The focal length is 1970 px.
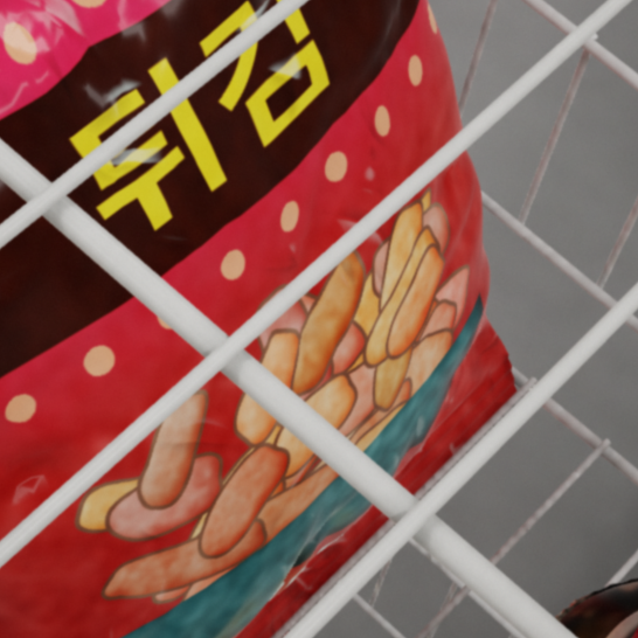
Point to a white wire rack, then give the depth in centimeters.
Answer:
[482,575], 17.8 centimeters

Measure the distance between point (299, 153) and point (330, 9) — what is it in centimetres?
2.6

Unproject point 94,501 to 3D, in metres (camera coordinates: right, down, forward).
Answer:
(-0.040, 0.033, 0.352)

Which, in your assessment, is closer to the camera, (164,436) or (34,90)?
(34,90)

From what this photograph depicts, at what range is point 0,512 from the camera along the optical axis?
1.136 feet

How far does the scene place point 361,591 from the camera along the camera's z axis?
1089 mm

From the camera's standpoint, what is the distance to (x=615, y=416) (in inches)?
45.71

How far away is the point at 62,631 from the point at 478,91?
3.032 ft

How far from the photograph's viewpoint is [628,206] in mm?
1233

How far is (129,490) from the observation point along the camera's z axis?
35.5 centimetres

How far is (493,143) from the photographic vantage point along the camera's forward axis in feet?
4.08

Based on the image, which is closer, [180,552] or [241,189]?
[241,189]

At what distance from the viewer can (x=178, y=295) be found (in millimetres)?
188

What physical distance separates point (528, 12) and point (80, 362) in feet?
3.28

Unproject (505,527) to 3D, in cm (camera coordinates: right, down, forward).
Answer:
(10.5, 11.8, 111.8)

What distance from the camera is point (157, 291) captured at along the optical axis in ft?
0.62

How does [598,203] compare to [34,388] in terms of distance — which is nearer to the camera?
[34,388]

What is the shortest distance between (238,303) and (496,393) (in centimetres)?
14.6
